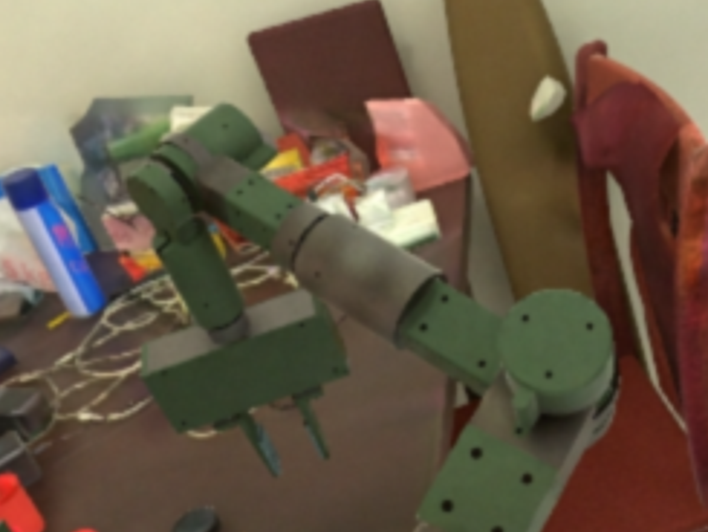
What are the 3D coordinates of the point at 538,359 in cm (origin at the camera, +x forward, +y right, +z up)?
(56.7, 10.0, -5.1)

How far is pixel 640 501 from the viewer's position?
4.413ft

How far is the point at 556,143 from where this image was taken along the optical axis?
150.5cm

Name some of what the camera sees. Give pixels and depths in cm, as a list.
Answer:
- dark grey power bank (15,414): 134.6 cm
- pink packet (434,137): 158.0 cm

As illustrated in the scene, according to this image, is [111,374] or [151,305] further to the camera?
[151,305]

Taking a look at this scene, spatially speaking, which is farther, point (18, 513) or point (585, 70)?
point (585, 70)

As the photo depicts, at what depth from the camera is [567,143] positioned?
1510 mm

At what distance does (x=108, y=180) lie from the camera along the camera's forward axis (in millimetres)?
1734

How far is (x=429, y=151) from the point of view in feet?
5.221

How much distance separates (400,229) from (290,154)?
249mm

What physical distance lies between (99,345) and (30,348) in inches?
5.36

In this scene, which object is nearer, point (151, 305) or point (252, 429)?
point (252, 429)

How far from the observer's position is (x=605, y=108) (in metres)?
1.330

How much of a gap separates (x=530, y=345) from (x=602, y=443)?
94.8 cm

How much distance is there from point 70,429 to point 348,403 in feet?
1.283

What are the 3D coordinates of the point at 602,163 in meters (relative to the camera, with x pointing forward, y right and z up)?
(1.286, 0.303, 0.125)

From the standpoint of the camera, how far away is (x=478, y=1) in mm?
1435

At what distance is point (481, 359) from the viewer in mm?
669
